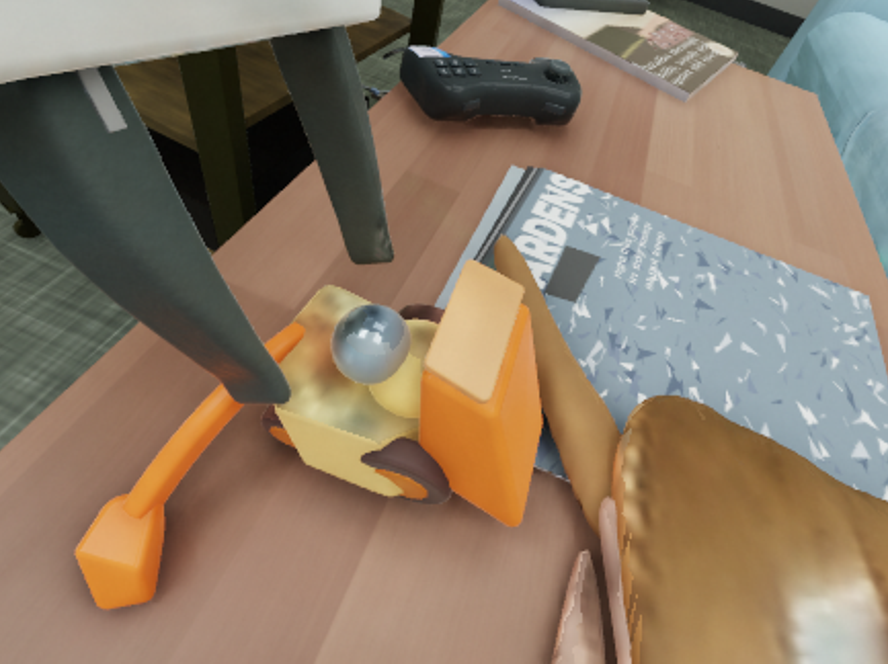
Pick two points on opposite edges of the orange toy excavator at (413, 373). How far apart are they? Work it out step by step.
Actual size: about 11.1 cm
Opposite edges: (270, 338), (541, 405)
Size in the image = sqrt((541 - 270)^2 + (405 - 338)^2) = 279 px
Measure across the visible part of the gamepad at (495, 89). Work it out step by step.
Actual size: about 15.1 cm
Opposite edges: (402, 80), (579, 98)
Size in the image = sqrt((579 - 402)^2 + (98 - 80)^2) = 178 px
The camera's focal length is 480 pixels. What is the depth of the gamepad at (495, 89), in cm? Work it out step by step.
Depth = focal length * actual size / size in the image = 480 * 15.1 / 178 = 40.7 cm
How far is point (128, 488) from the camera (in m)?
0.187
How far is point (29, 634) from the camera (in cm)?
15.5
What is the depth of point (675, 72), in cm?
55.3
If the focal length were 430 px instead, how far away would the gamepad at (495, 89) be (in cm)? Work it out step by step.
Depth = focal length * actual size / size in the image = 430 * 15.1 / 178 = 36.5 cm
